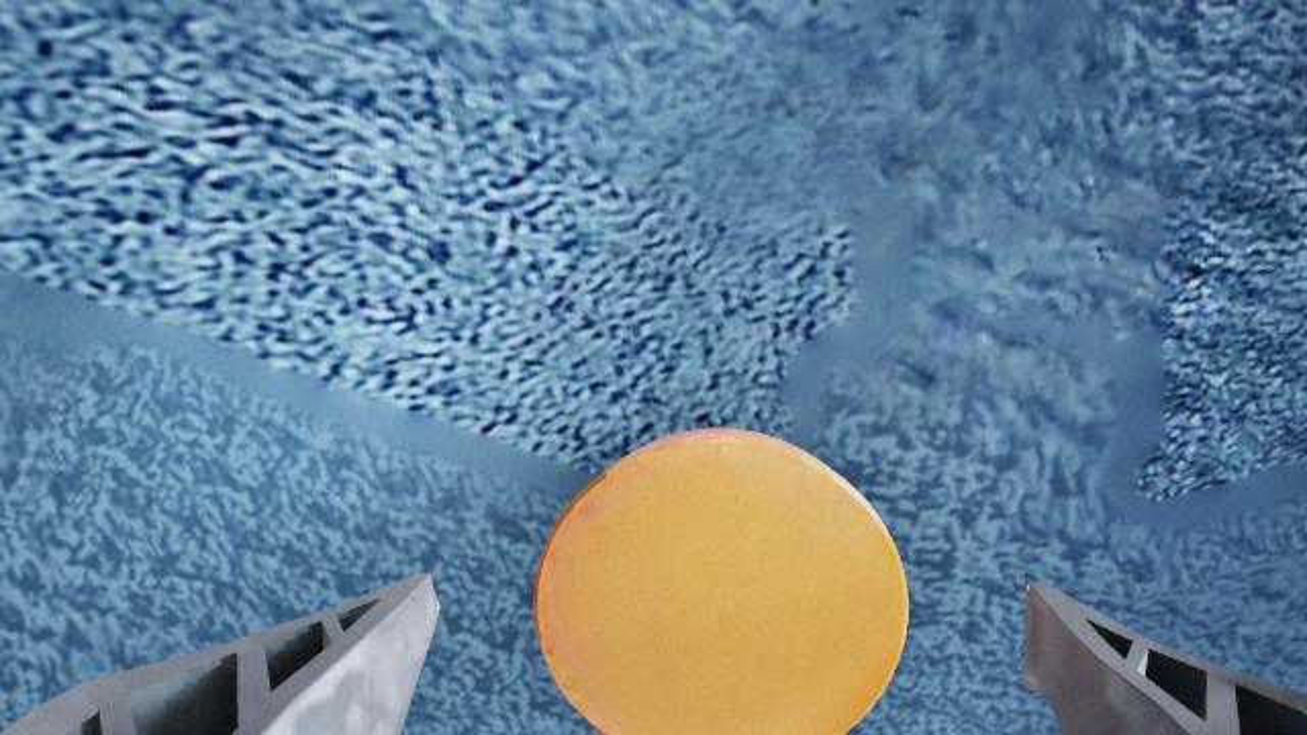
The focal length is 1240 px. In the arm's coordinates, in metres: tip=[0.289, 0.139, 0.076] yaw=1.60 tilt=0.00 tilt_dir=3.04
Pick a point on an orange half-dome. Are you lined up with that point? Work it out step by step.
Orange half-dome: pixel (634, 582)
Going straight down, the gripper lands at: (726, 615)
Offset right in the image ≈ -0.010 m
Offset up in the image ≈ 0.003 m
Image right, in the arm's axes = (cos(yaw), sin(yaw)) = (cos(1.60), sin(1.60)) = (-0.029, 1.000)
Image up, in the arm's axes = (-sin(yaw), cos(yaw)) = (-1.000, -0.029)
Move = offset right × image right + offset up × image up = -0.010 × (-0.029, 1.000) + 0.003 × (-1.000, -0.029) = (-0.003, -0.010) m
New position = tip + move = (0.289, 0.139) + (-0.003, -0.010) = (0.286, 0.129) m
Distance to move = √((-0.003)² + (-0.010)²) = 0.010 m
Lined up (within 0.02 m)? 0.010 < 0.02, so yes
